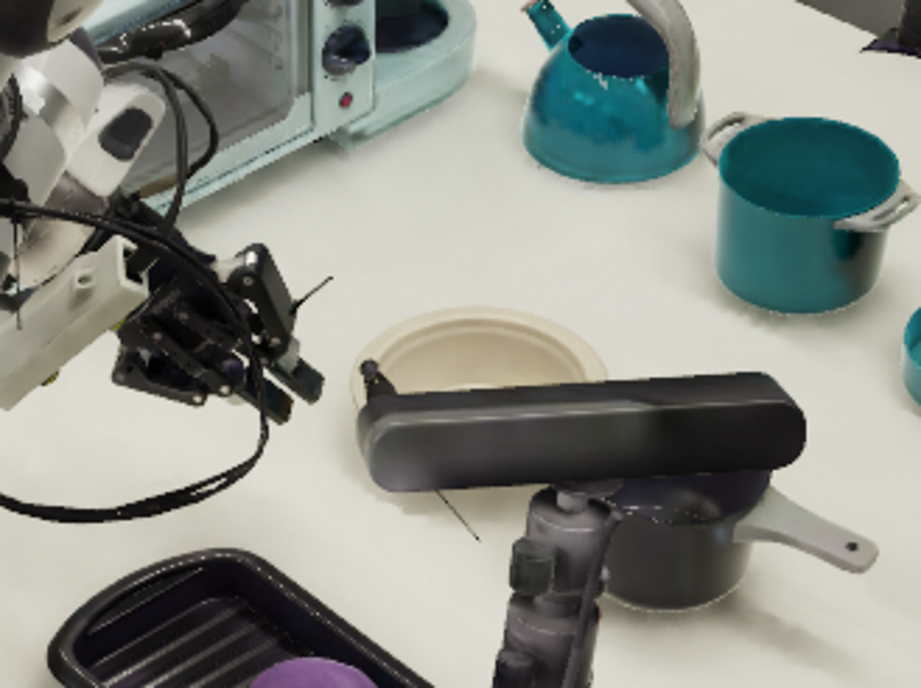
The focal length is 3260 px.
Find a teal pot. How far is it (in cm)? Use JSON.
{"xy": [779, 222], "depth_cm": 202.5}
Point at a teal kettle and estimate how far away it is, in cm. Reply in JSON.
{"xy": [639, 93], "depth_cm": 216.4}
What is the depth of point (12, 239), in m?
1.728
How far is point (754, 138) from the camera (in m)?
2.100
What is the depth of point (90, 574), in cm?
194.5
